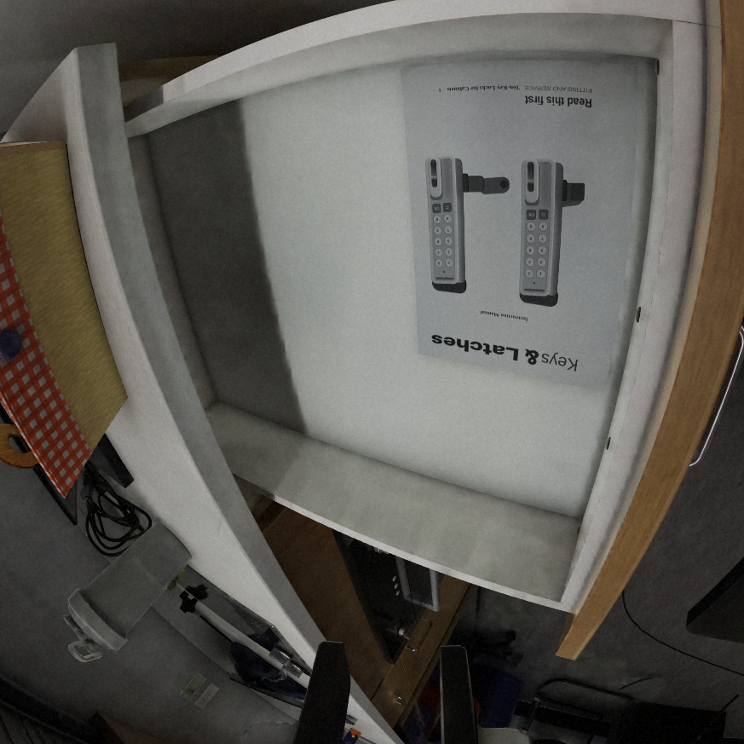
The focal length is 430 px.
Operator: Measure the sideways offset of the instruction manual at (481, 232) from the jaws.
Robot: right: 4.5 centimeters
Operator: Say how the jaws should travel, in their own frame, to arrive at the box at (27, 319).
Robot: left: 24.3 centimeters, up: 9.1 centimeters and forward: 11.0 centimeters
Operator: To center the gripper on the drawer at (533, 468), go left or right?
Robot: right
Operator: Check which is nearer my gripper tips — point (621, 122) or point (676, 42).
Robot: point (676, 42)
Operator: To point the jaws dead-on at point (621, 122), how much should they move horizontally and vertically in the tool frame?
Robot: right: 11.8 centimeters and up: 19.4 centimeters
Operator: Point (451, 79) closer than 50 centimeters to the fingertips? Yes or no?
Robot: yes
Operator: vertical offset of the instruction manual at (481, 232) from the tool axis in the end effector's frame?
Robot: up: 13.1 centimeters
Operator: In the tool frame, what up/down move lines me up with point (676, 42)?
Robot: up: 19.1 centimeters
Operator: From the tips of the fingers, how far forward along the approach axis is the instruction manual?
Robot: 20.3 centimeters
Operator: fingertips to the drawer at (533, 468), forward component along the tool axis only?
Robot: 25.2 centimeters
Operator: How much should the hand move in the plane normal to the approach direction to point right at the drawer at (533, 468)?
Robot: right: 10.2 centimeters and down: 6.0 centimeters
